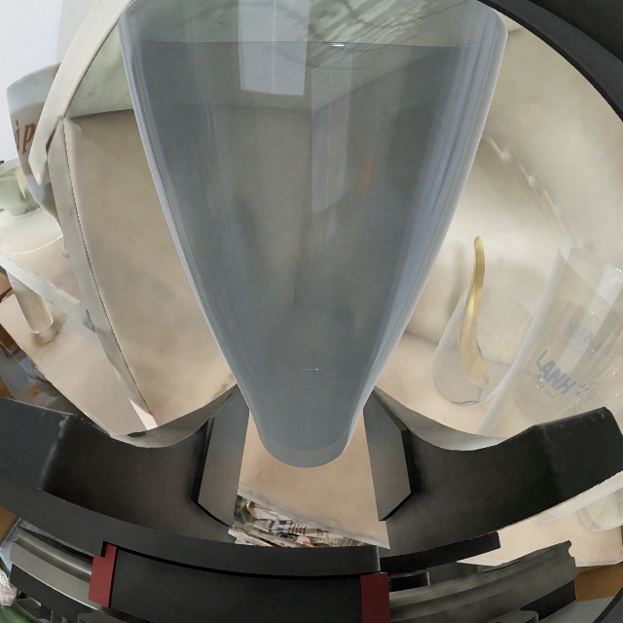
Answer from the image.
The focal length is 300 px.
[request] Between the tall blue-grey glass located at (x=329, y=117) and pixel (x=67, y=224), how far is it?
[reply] 9.8 centimetres.
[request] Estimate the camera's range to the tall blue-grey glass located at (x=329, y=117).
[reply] 3.1 centimetres.
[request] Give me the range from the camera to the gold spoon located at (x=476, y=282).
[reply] 19.5 centimetres.
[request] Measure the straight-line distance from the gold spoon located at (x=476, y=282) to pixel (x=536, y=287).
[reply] 10.3 centimetres.
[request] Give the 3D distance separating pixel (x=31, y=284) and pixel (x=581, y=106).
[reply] 40.8 centimetres.
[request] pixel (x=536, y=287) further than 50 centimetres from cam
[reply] No.
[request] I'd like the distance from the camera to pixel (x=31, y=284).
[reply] 12.6 centimetres.
